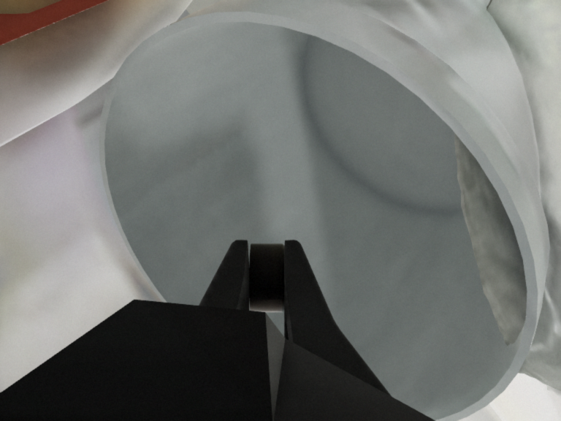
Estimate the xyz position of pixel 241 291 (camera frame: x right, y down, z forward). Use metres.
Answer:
(-0.007, 0.015, 0.118)

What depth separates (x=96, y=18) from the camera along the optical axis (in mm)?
113

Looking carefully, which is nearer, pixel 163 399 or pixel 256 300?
pixel 163 399

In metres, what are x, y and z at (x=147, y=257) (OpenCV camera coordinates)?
(-0.039, 0.014, 0.182)

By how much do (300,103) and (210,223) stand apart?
0.061 m

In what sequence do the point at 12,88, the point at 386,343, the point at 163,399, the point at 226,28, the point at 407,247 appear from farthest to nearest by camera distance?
the point at 407,247, the point at 386,343, the point at 226,28, the point at 12,88, the point at 163,399

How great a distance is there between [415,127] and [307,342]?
13.0cm

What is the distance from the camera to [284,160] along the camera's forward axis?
0.223m

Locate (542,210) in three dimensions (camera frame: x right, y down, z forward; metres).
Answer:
(0.049, 0.000, 0.116)

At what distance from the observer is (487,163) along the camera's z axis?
0.105 metres

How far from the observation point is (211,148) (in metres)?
0.197

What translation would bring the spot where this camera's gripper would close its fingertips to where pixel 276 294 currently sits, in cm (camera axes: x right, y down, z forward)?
(0.2, 0.9, 0.1)

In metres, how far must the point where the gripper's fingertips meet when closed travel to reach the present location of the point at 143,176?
0.054

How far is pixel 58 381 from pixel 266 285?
0.124 meters

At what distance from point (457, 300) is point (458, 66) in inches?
3.38

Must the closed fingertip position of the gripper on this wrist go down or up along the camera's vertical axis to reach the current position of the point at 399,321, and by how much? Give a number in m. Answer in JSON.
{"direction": "down", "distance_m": 0.023}

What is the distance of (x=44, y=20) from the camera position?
3.88 inches

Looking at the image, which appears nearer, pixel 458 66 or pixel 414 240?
pixel 458 66

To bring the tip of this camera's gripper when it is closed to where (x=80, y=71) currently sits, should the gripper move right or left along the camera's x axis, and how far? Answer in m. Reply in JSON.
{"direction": "left", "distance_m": 0.039}

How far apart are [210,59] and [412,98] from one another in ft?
0.242

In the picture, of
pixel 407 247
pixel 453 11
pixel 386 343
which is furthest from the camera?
pixel 407 247

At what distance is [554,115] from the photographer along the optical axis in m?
0.131

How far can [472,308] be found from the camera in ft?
0.570

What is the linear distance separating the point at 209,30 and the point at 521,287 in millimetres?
92

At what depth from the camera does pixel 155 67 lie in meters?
0.150

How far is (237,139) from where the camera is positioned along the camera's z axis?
20.6cm
